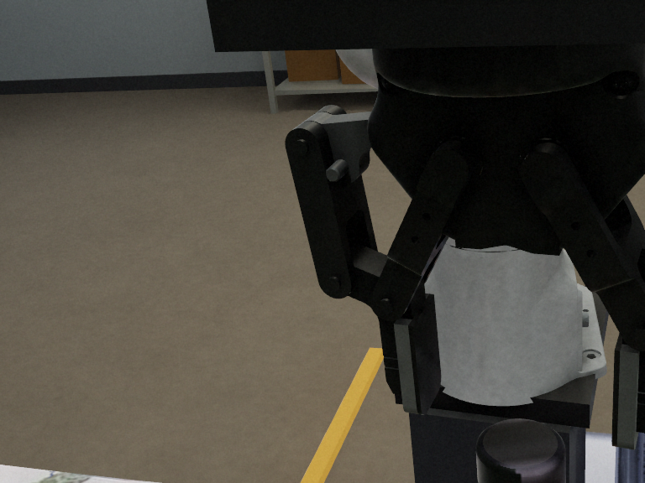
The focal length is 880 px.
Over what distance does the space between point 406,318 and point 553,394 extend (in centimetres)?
50.1

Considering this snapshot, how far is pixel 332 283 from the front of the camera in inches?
11.38

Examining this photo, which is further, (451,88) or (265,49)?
(451,88)

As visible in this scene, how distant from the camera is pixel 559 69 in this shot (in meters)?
0.210

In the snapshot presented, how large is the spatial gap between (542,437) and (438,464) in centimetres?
52.4

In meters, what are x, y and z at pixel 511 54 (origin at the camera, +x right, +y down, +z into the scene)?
(0.045, -0.044, 0.209)

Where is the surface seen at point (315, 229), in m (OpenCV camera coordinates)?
(-0.002, -0.004, 0.284)

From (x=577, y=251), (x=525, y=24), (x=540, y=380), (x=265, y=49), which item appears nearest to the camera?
(x=525, y=24)

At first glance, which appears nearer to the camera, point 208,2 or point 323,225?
point 208,2

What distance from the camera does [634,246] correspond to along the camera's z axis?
25.4cm

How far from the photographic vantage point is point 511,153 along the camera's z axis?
24.6cm

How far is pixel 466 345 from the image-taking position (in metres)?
0.752

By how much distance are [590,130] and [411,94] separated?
50 mm

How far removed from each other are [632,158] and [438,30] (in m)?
0.088

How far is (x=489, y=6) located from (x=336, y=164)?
11.4 centimetres

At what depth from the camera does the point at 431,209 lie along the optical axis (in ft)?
0.845

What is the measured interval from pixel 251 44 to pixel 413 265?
10.3 centimetres

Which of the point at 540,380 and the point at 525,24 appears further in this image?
the point at 540,380

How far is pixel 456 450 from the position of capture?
2.597 ft

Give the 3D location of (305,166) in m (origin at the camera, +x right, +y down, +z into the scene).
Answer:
(-0.005, -0.023, 0.276)

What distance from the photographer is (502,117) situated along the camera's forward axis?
0.243m

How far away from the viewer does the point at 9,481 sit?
76.5 centimetres

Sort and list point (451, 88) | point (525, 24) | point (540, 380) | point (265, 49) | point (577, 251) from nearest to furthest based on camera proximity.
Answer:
point (525, 24)
point (265, 49)
point (451, 88)
point (577, 251)
point (540, 380)
